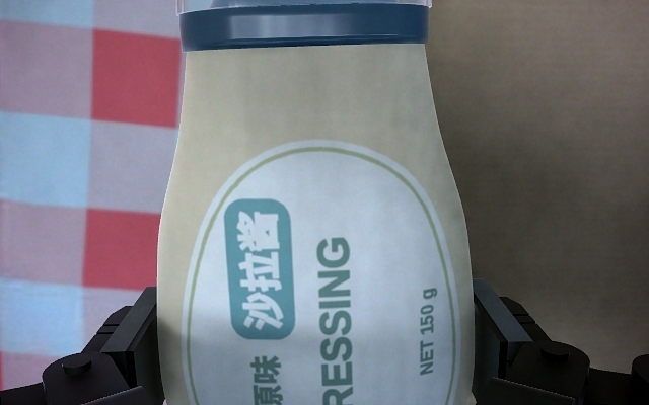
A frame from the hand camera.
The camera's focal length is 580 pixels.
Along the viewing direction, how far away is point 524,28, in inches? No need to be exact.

10 inches

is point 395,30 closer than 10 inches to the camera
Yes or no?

yes

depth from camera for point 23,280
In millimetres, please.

279 millimetres

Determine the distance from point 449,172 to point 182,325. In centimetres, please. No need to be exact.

6 centimetres

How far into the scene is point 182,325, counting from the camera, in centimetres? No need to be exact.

12 centimetres

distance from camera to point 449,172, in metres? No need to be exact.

0.12 metres

